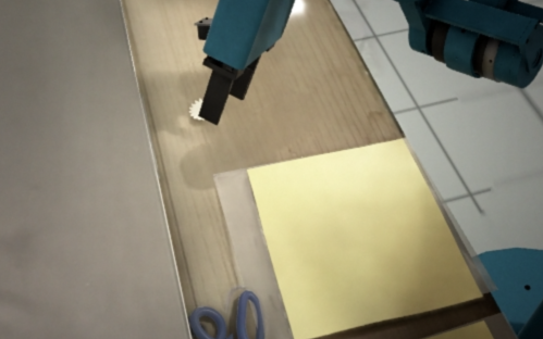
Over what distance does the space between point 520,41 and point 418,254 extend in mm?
256

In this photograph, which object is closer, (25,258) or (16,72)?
(25,258)

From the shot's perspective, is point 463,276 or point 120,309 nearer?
point 120,309

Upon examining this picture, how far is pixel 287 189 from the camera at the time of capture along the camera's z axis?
792 millimetres

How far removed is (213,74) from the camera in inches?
27.07

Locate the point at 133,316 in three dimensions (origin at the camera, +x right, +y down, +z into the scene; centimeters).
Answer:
(-10.8, 11.5, 51.1)

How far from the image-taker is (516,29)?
27.43 inches

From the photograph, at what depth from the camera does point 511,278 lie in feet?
4.561

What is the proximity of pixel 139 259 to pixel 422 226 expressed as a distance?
1.174 feet

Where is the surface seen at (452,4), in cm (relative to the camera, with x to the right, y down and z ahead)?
(20.7, -18.9, 74.5)

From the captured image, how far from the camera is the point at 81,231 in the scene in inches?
22.04

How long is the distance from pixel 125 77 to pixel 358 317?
1.145 feet

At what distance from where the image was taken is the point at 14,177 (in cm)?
59.7

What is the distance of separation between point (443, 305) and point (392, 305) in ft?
0.180

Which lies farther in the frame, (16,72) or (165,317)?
(16,72)

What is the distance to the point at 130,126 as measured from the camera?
0.633 m

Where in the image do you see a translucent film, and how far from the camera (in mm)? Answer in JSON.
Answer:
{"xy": [250, 248], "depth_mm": 744}

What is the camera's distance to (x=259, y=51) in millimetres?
686
